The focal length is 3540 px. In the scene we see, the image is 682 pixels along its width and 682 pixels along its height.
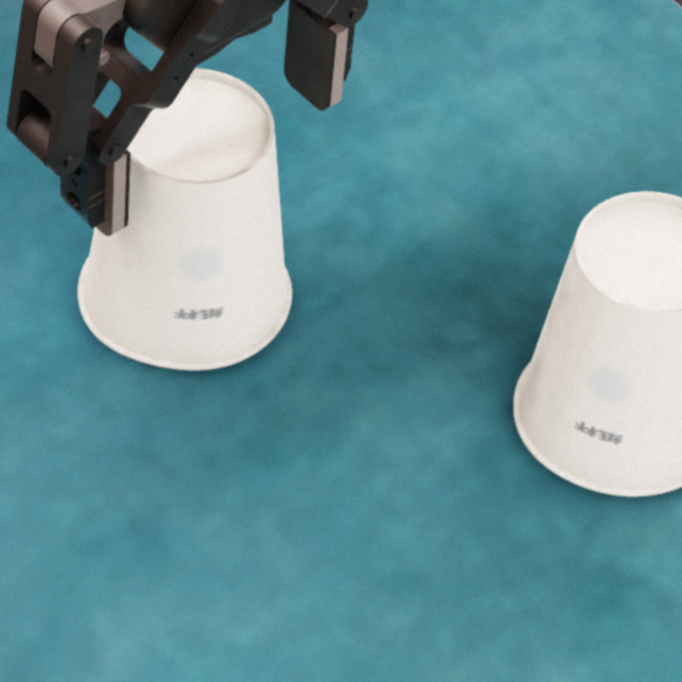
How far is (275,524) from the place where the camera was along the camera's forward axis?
3.800 feet

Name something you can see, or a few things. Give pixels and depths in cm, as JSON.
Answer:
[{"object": "white paper cup", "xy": [635, 255], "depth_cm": 113.8}]

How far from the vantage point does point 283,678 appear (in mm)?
1119

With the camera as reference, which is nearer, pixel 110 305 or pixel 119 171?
pixel 119 171

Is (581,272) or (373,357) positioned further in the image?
(373,357)

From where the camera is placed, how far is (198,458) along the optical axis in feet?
3.850

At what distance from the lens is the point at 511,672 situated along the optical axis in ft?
3.698

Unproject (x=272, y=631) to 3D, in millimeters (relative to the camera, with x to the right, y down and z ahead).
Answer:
(-22, 93, 1131)

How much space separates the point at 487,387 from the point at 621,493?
0.062 meters

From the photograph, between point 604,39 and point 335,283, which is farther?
point 604,39

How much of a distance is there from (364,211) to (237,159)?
10.7 cm

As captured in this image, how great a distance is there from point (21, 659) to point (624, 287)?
0.736 feet

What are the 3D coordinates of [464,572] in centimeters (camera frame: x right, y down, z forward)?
(4.0, 7.5, 115.1)

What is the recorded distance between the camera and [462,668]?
112.7 cm

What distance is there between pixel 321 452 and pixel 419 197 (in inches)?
4.80

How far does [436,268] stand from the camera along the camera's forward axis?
1235 millimetres

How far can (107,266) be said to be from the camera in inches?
46.53

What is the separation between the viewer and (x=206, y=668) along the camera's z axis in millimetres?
1120
